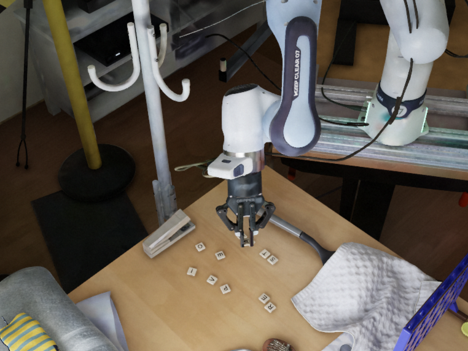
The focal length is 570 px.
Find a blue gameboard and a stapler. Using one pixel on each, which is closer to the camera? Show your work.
Blue gameboard: pixel (430, 317), depth ≈ 102.4 cm
Stapler: pixel (156, 244), depth ≈ 134.1 cm
Comparison: 102.4 < 134.1
Closer: blue gameboard
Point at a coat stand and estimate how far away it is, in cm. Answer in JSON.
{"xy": [162, 194], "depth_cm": 183.3}
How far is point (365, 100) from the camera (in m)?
1.63
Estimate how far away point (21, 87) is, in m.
2.84
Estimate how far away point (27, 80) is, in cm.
284.4
